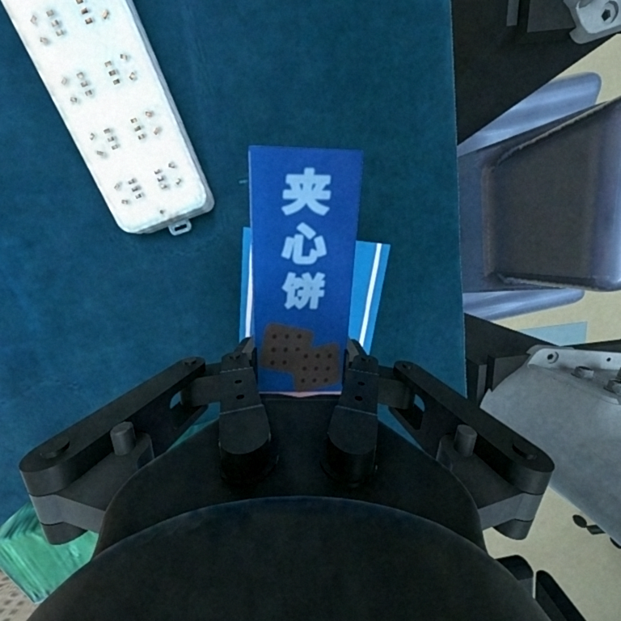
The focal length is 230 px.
- Check whether the distance from the camera to the white power strip @ 102,64 exceeds 3.6in. Return a boolean.
- True
- Check whether the distance from the camera to pixel 304,119 exceeds 20in. Return a boolean.
- False
- Check whether the distance from the camera to pixel 364,397 exceeds 7in. Return a boolean.
- False
- Check whether the distance from the camera to pixel 179,565 exceeds 0.4in. Return a boolean.
- True
- Check whether the distance from the camera to pixel 254,111 exceeds 6in. Return a boolean.
- True
- Measure the straight-line distance from pixel 179,565 to the white power strip @ 102,64.
- ~13in
